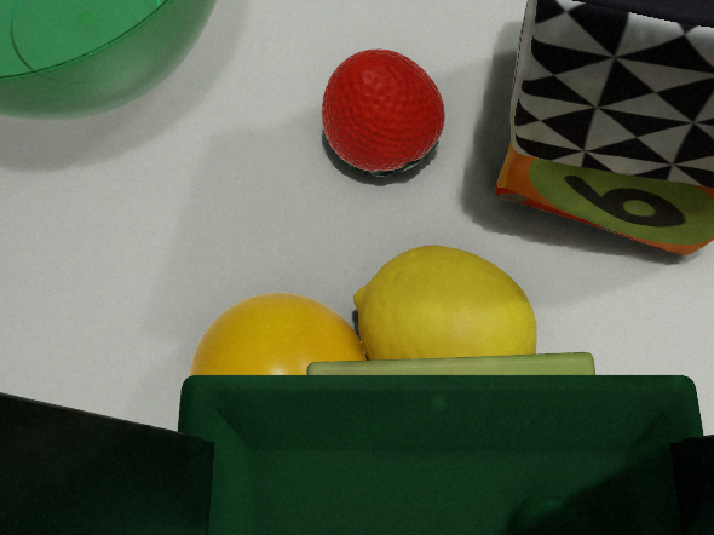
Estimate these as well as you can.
Question: What would you say the width of the red toy strawberry is? No need to be exact.
Answer: 4 cm

Question: What distance is the red toy strawberry from the camera at? No need to be exact.
Answer: 33 cm

